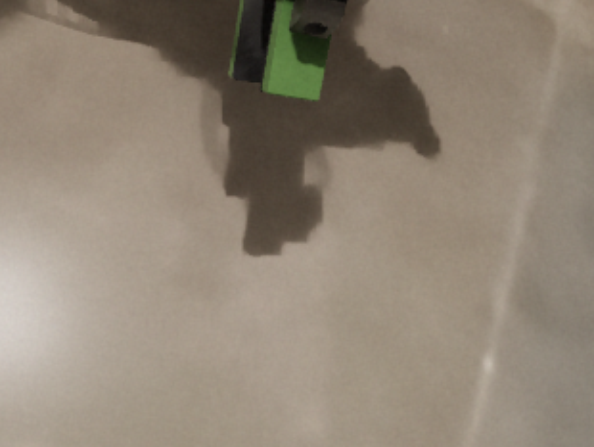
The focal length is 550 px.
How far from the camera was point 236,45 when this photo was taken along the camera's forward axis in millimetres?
251

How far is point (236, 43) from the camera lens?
0.825ft

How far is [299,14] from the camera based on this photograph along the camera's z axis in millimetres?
200

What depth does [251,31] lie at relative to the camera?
0.249 metres

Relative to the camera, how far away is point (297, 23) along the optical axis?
203 millimetres
